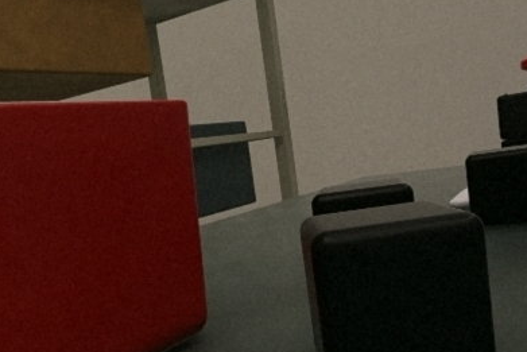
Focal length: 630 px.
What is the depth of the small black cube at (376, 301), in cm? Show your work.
Physical size ≈ 2.9 cm
Endpoints: (310, 309), (490, 290)
Size in the image = √((490 − 310)² + (309 − 290)²) = 181 px
Distance = focal length × physical size ÷ size in the image = 630 × 2.9 ÷ 181 = 10.1 cm
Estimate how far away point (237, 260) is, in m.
0.274
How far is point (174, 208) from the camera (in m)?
0.151
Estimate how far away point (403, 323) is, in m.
0.103
